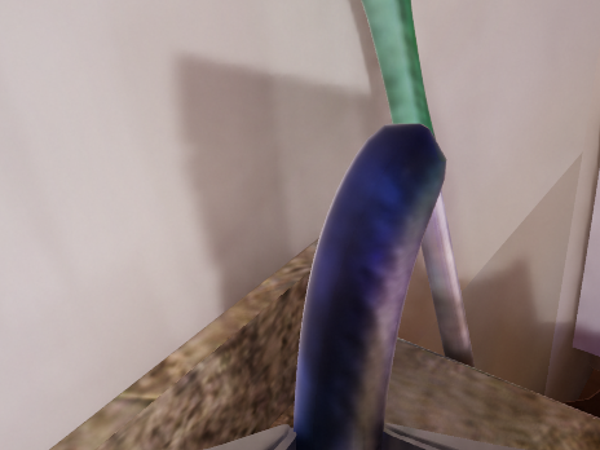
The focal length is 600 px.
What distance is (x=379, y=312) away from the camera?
6.2cm

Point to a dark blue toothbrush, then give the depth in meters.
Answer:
[356,347], 0.064 meters

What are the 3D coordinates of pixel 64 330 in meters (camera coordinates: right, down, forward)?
(-0.095, 0.042, 0.241)

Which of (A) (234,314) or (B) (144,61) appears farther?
(A) (234,314)

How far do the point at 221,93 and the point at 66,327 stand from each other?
0.399 feet

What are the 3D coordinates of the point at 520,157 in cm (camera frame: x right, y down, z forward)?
(22.6, -6.9, 62.3)

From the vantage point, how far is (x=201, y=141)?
275 millimetres

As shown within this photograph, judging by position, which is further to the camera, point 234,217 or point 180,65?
point 234,217

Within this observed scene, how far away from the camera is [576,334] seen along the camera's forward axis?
1.060 metres

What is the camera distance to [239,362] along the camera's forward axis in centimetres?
30.7

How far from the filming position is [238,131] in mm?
292

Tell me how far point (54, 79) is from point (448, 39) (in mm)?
303

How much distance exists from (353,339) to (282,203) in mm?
270

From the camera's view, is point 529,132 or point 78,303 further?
point 529,132

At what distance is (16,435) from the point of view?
235 mm

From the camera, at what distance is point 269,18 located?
0.290m

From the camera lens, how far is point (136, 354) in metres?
0.275

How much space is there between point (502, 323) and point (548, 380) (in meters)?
0.408
